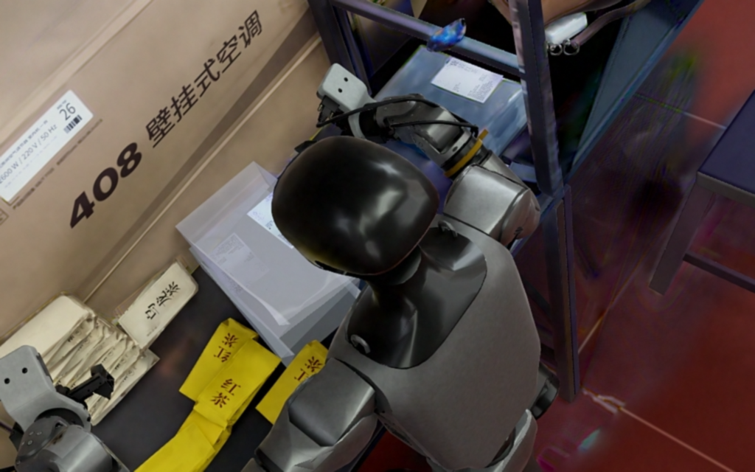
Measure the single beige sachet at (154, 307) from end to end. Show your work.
Physical size ≈ 13.3 cm
Edge pixels: (130, 336), (187, 270)
Size in the image = √((187 - 130)² + (336 - 270)²) = 87 px
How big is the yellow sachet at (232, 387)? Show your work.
Physical size ≈ 12.2 cm
Edge pixels: (209, 419), (263, 347)
Size in the image = √((263 - 209)² + (419 - 347)²) = 90 px
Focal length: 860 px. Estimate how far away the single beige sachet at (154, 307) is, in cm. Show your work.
Distance = focal length · physical size / size in the image = 860 · 13.3 / 87 = 131.5 cm
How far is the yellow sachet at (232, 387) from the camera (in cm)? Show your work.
Distance = focal length · physical size / size in the image = 860 · 12.2 / 90 = 116.6 cm
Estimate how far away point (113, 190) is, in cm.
111.9
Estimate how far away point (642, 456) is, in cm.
179.1
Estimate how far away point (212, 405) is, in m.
1.150
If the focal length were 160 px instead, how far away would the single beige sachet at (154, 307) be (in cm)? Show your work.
Distance = focal length · physical size / size in the image = 160 · 13.3 / 87 = 24.5 cm
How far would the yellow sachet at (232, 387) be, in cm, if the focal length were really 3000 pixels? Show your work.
Distance = focal length · physical size / size in the image = 3000 · 12.2 / 90 = 406.7 cm
